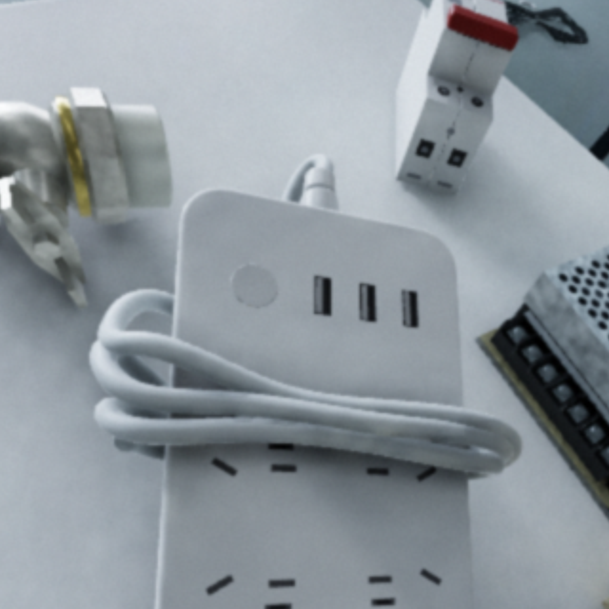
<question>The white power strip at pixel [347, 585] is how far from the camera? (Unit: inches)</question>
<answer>5.5 in.</answer>
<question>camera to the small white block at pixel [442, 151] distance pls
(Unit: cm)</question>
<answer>30.5 cm.</answer>
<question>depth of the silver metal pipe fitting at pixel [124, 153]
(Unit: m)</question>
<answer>0.235 m.</answer>
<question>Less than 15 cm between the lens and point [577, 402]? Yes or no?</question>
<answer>No.</answer>
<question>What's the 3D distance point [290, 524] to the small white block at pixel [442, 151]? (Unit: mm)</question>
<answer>219 mm.</answer>
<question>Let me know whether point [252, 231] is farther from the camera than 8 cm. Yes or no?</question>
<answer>Yes.</answer>
